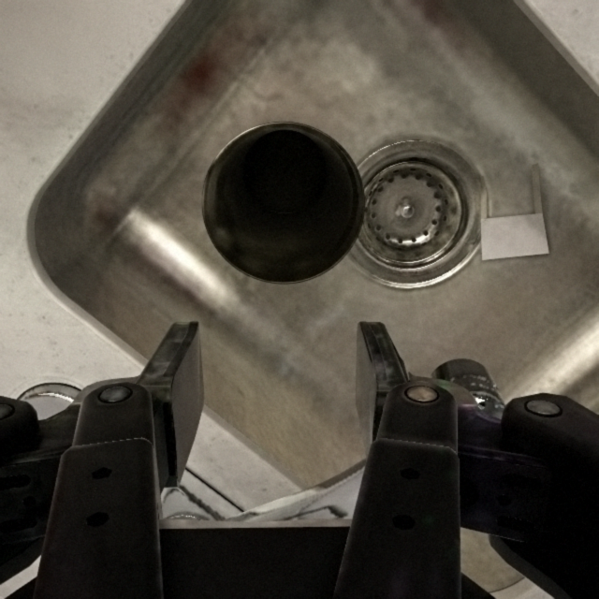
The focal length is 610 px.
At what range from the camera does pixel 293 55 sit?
0.43 m

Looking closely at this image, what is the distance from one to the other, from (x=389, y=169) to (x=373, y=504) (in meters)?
0.42

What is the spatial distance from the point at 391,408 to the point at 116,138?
375 millimetres

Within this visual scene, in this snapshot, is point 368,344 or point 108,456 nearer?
point 108,456

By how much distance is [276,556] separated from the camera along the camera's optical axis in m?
0.07

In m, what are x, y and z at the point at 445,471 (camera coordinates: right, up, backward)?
(0.018, -0.021, -0.074)

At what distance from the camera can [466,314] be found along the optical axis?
1.609 ft

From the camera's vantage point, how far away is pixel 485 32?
0.39 m

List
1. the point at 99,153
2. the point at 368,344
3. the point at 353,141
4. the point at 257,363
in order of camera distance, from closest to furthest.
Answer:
the point at 368,344 < the point at 99,153 < the point at 353,141 < the point at 257,363

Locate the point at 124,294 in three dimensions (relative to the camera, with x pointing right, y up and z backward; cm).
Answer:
(-12.0, 0.4, -41.6)

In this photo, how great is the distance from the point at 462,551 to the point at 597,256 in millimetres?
250

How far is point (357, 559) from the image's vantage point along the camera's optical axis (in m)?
0.06

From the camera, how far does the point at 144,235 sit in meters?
0.47

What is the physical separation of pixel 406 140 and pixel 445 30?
78 millimetres

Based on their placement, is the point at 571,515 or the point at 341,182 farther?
the point at 341,182

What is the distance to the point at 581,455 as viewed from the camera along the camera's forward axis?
8.6cm

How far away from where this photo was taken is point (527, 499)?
9.6cm
